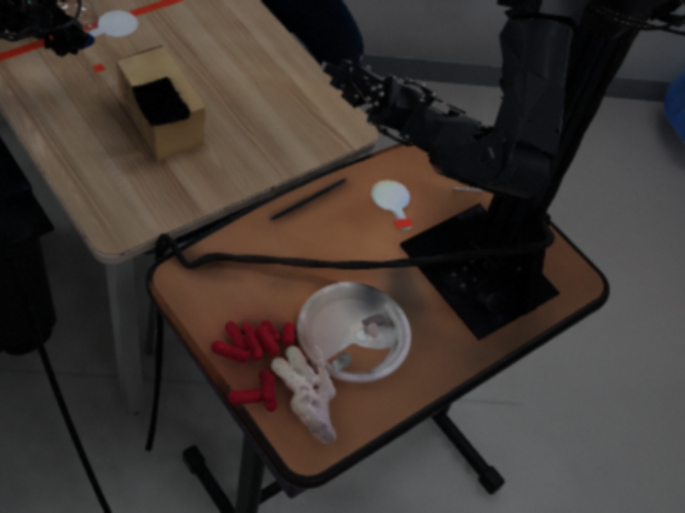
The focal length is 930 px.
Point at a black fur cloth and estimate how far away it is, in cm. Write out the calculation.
Pixel: (160, 99)
Edge pixels: (140, 108), (180, 96)
Size in pixels = sqrt((180 - 140)^2 + (108 - 96)^2) = 42 px
Physical size ≈ 7.4 cm
Depth = focal length * physical size / size in pixels = 930 * 7.4 / 42 = 163.9 cm
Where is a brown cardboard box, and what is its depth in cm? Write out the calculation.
Pixel: (177, 136)
Edge pixels: (132, 55), (191, 149)
Size in pixels = sqrt((191 - 132)^2 + (149 - 55)^2) = 111 px
Physical size ≈ 20.4 cm
Depth = focal length * physical size / size in pixels = 930 * 20.4 / 111 = 170.9 cm
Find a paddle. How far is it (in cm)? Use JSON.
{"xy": [383, 198], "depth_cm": 169.4}
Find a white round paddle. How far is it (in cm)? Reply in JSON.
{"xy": [112, 24], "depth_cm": 169.2}
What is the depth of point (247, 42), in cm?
192.1
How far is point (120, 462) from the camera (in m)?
2.126
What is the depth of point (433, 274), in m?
1.596
